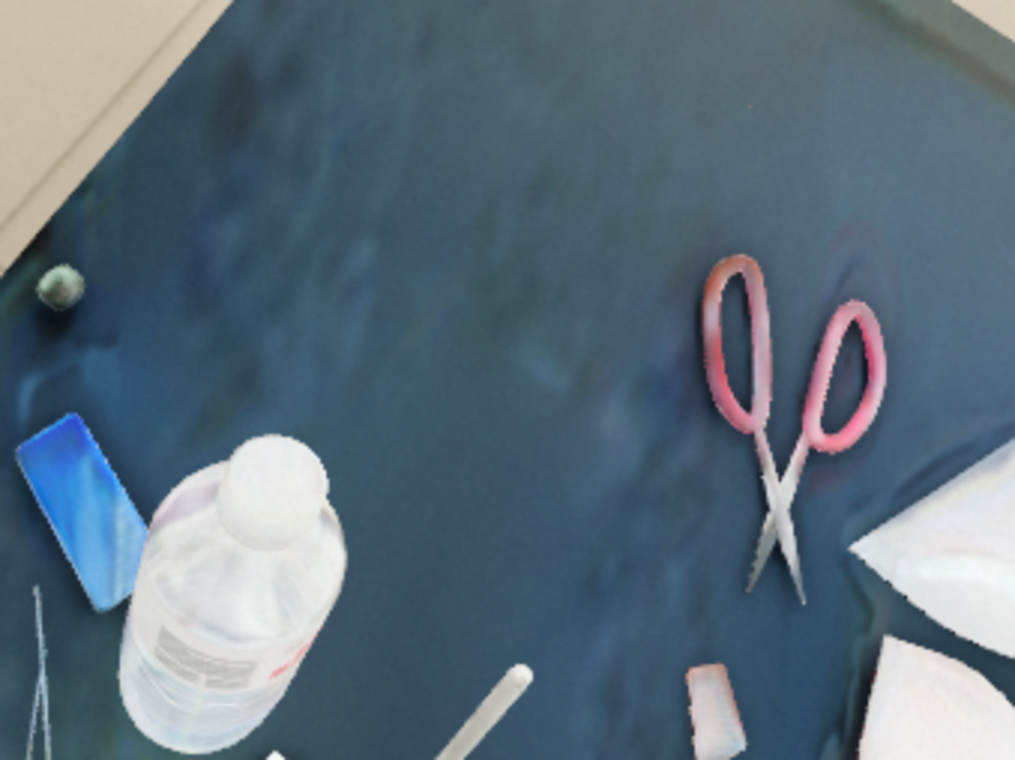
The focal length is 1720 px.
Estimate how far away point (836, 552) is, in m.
0.842
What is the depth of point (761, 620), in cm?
81.4
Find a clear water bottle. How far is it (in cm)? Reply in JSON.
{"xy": [211, 665], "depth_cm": 58.2}
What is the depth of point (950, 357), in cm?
91.1
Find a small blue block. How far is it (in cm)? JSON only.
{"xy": [115, 558], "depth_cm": 71.1}
